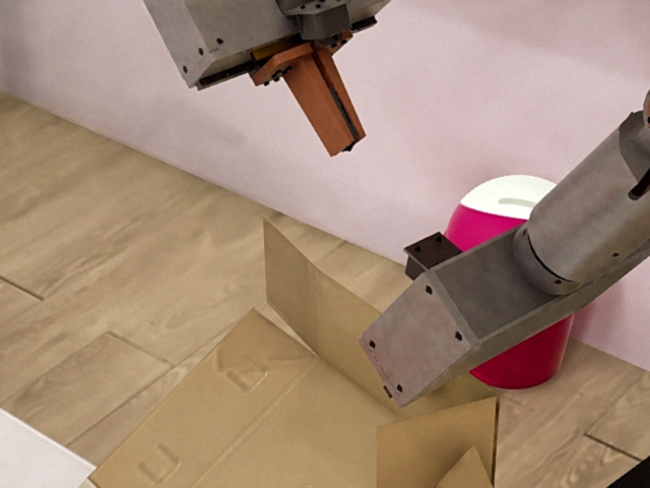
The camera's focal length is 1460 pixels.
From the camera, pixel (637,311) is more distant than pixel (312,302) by 5 feet.
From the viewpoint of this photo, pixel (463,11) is 8 feet away.
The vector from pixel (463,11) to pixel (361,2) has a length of 5 feet.
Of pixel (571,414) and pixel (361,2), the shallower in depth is pixel (361,2).
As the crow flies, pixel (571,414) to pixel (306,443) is 5 feet.
